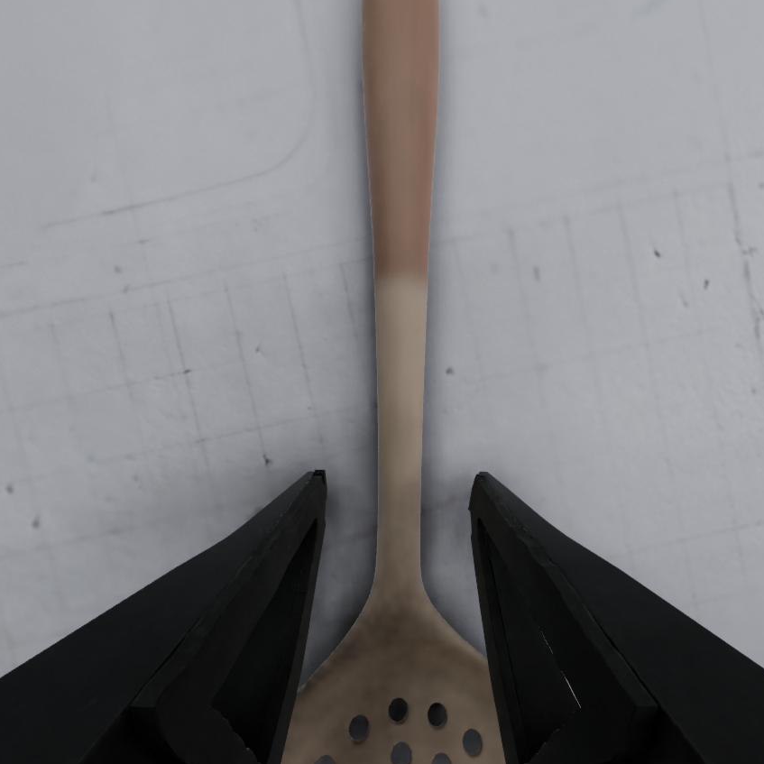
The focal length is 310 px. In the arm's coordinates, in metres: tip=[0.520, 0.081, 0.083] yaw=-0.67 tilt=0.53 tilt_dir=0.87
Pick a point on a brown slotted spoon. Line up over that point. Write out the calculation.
Brown slotted spoon: pixel (395, 118)
Where the gripper would land: (397, 481)
Offset right in the picture ≈ -0.003 m
Offset up in the picture ≈ 0.106 m
Picture right, in the arm's axes = (cos(yaw), sin(yaw)) = (cos(-0.67), sin(-0.67)) = (0.784, -0.621)
Picture up, in the arm's axes = (-sin(yaw), cos(yaw)) = (0.621, 0.784)
Move = offset right × picture right + offset up × picture up = -0.003 × (0.784, -0.621) + 0.106 × (0.621, 0.784) = (0.063, 0.085) m
Goal = tip + move = (0.520, 0.081) + (0.063, 0.085) = (0.583, 0.166) m
Distance to move = √(0.063² + 0.085²) = 0.106 m
Lined up before the move (within 0.02 m)? 0.106 ≥ 0.02, so no
